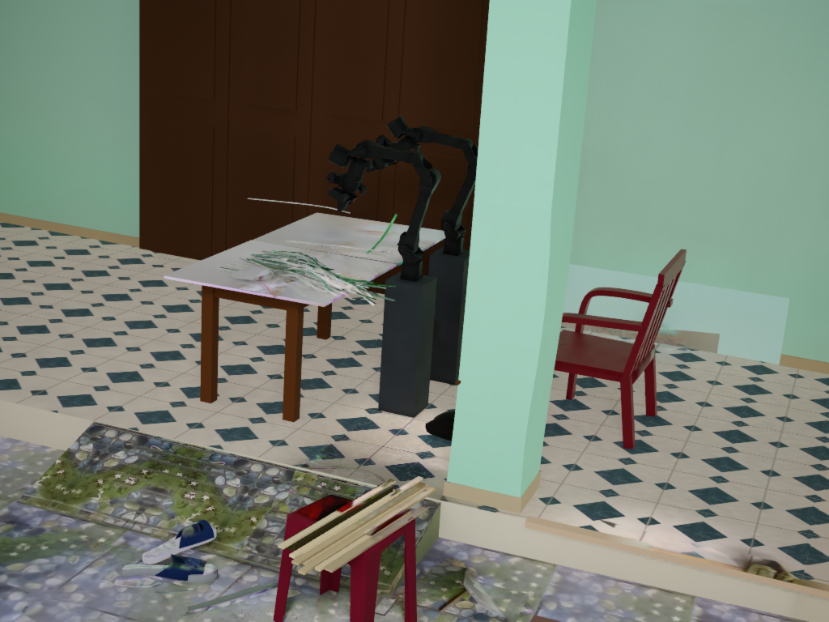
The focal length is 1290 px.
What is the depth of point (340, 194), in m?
4.447
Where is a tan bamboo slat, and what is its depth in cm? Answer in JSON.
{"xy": [414, 490], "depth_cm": 350.2}
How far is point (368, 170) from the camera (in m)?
4.921
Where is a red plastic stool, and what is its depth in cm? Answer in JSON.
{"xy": [362, 576], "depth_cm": 319.0}
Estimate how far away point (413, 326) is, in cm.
451.8
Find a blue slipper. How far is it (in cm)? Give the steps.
Position in the image: (200, 537)
Edge pixels: (142, 555), (212, 527)
Span in the image = √((212 − 142)² + (555 − 527)²) = 75 px
Real span ≈ 21.8 cm
Distance from the camera = focal length × real span / span in the image = 1290 × 21.8 / 75 = 375.0 cm
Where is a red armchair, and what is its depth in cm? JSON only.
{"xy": [594, 357], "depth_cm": 458.9}
